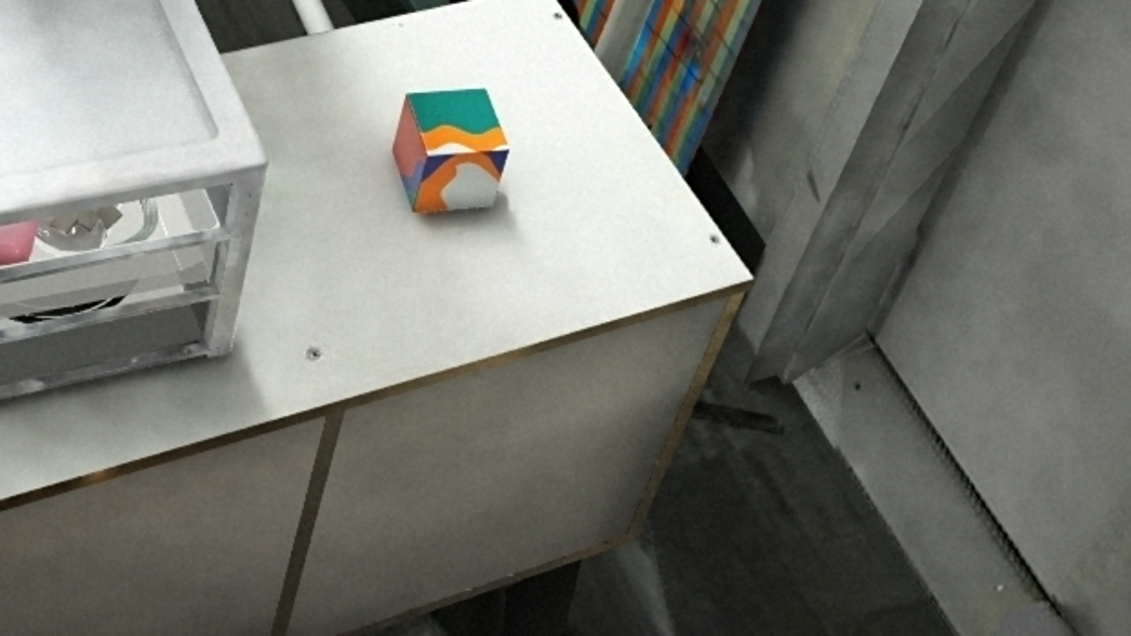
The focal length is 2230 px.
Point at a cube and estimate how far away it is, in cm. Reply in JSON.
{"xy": [451, 171], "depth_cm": 144.9}
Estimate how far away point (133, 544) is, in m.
1.359
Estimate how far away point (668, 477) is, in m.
2.399
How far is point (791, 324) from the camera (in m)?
2.456
